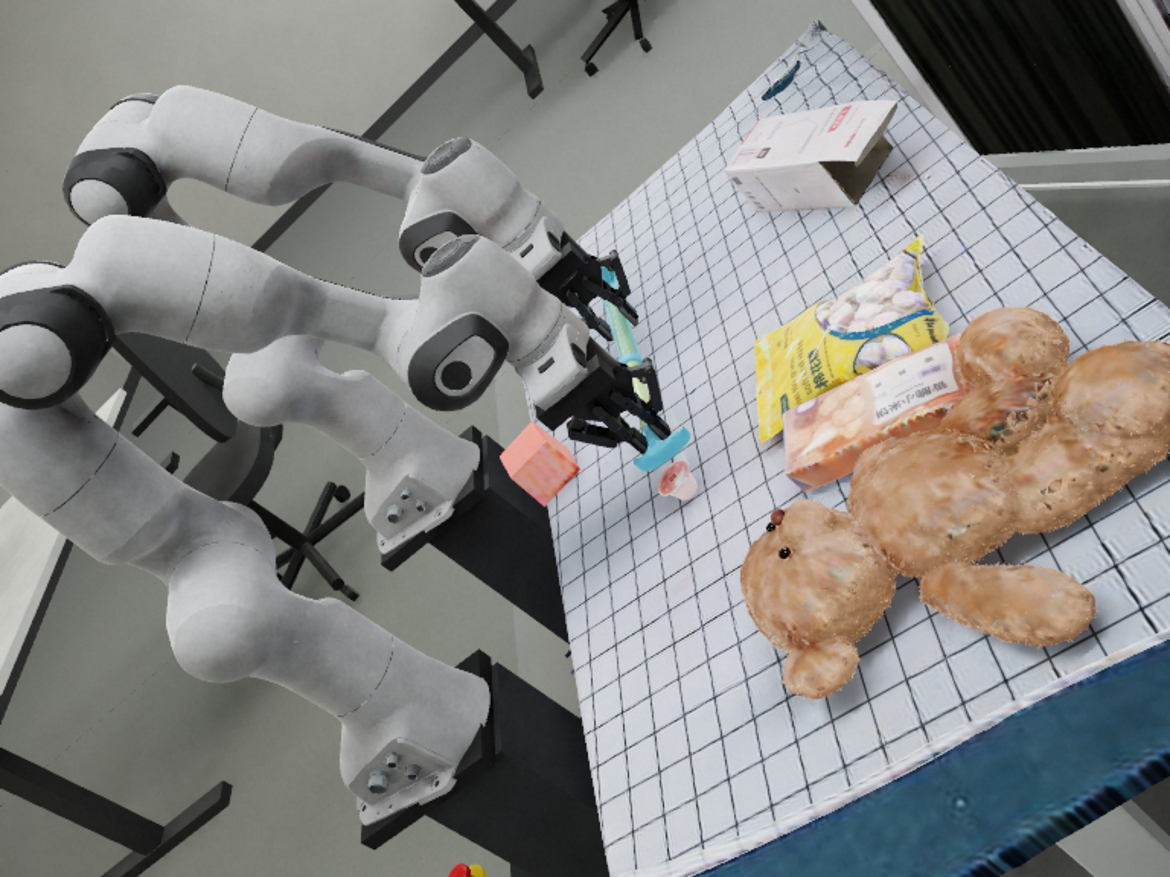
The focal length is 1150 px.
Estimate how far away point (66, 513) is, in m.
1.100
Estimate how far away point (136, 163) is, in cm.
136.2
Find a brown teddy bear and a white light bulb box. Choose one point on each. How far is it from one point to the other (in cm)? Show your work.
Brown teddy bear: at (1021, 468), depth ≈ 96.3 cm
White light bulb box: at (786, 171), depth ≈ 150.6 cm
Offset in the image plane ≈ 38.7 cm
Depth offset = 150.6 - 96.3 = 54.3 cm
Total distance = √(offset in the image plane² + depth offset²) = √(38.7² + 54.3²) = 66.7 cm
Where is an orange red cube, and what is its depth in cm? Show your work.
Position in the image: (526, 465)
Edge pixels: (514, 440), (563, 485)
Apparent span = √((563 - 514)² + (485 - 440)²) = 67 px
True span ≈ 9.5 cm
Distance from the camera = focal length · true span / apparent span = 1150 · 9.5 / 67 = 163.1 cm
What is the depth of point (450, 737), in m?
1.322
